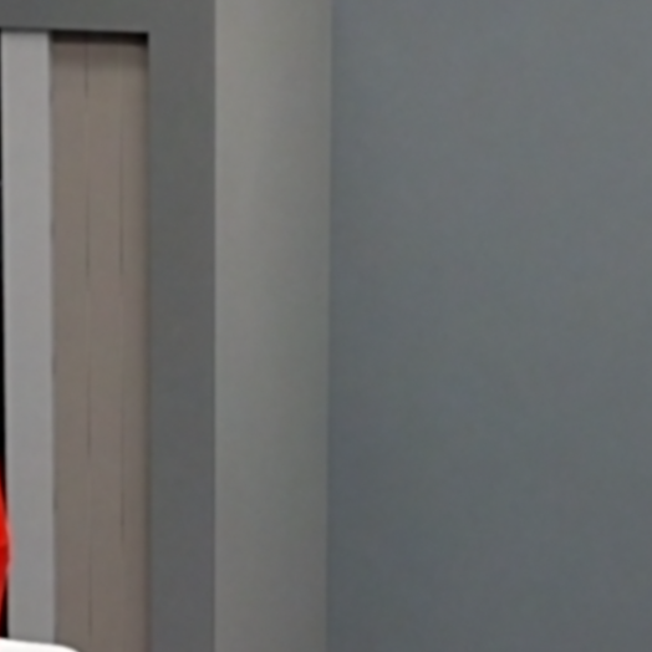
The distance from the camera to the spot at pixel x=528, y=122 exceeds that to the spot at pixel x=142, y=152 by 0.35 meters.
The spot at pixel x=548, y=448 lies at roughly 2.51 meters from the camera.
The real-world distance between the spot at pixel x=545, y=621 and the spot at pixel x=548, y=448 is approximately 0.19 meters.
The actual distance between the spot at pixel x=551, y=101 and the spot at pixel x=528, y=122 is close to 0.03 meters.
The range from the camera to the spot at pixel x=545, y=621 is 2.55 meters.
